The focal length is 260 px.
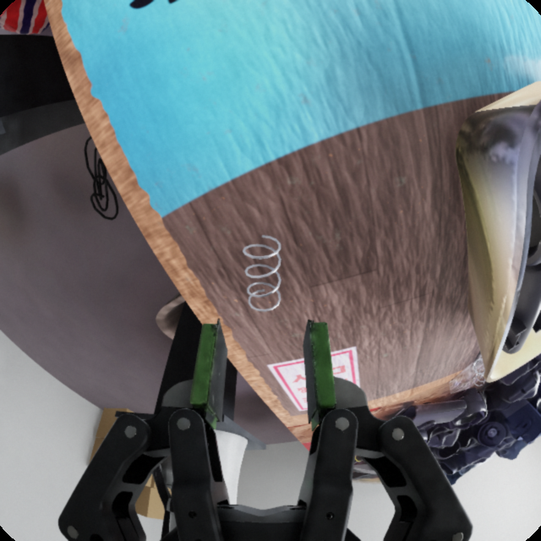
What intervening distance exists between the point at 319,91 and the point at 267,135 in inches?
1.25

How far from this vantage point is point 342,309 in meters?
0.178

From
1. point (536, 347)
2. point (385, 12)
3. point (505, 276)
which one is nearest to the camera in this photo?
point (385, 12)

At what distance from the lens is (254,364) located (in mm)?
222

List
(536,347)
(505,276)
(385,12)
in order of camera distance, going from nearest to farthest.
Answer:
1. (385,12)
2. (505,276)
3. (536,347)

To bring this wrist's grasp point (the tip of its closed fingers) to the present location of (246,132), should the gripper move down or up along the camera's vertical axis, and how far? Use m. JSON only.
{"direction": "up", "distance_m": 0.091}

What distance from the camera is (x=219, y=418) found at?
3.46 inches

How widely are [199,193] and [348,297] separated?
0.116 meters

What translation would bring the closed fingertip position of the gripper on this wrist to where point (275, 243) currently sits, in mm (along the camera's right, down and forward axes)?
(5, -43, 32)

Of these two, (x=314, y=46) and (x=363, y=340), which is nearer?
(x=314, y=46)

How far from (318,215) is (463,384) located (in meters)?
0.376

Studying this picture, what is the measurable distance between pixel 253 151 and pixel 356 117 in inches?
2.04

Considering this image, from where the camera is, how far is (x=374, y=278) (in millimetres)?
160

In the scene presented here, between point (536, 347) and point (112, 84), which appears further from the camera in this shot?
point (536, 347)

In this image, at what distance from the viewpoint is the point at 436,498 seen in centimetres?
4.4

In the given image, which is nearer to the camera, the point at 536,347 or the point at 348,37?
the point at 348,37

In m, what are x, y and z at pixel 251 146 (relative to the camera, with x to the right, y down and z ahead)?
(-0.009, -0.058, 0.110)

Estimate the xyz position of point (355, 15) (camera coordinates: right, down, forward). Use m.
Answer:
(0.037, -0.112, 0.068)

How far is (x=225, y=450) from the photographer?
1.124 ft

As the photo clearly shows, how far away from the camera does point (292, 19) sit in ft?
0.236

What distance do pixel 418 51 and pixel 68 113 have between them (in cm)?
43.2

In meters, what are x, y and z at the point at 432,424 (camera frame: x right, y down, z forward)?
(0.265, 0.253, 0.308)

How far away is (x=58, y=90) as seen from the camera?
183 millimetres

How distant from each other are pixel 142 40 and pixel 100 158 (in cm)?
95.8

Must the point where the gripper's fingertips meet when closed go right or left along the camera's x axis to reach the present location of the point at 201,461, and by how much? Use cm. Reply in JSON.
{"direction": "left", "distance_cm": 1.8}

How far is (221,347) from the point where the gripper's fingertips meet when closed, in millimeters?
20

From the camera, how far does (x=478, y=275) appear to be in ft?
0.428
